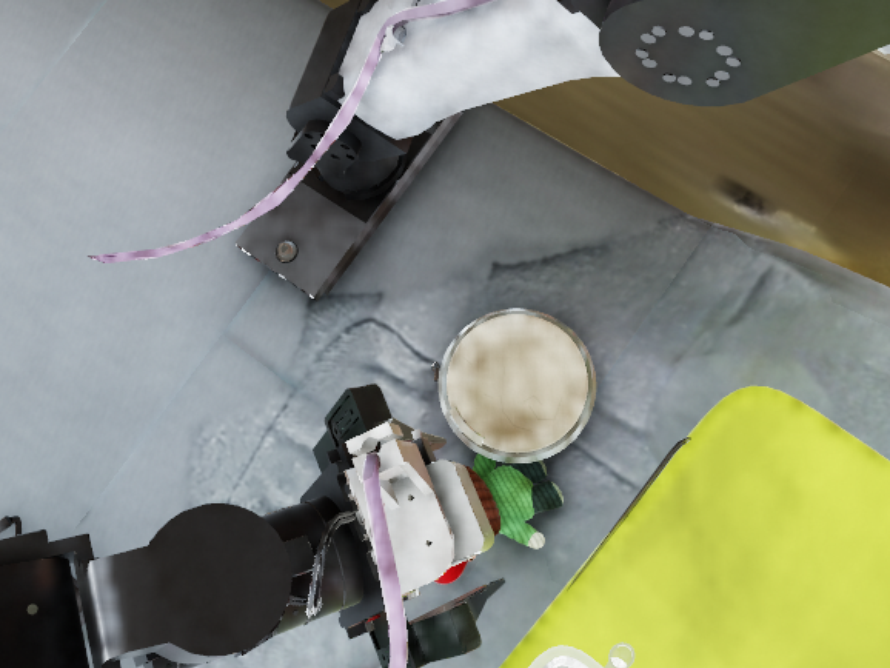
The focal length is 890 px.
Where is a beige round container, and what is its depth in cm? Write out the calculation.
Position in the image: (522, 373)
Edges: (462, 331), (572, 441)
Apparent size = √((572 - 462)² + (441 - 331)²) = 156 px
Actual size ≈ 10.3 cm
Depth = focal length × actual size / apparent size = 890 × 10.3 / 156 = 58.8 cm
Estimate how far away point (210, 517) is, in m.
0.34
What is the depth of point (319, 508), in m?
0.44
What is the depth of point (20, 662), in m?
0.36
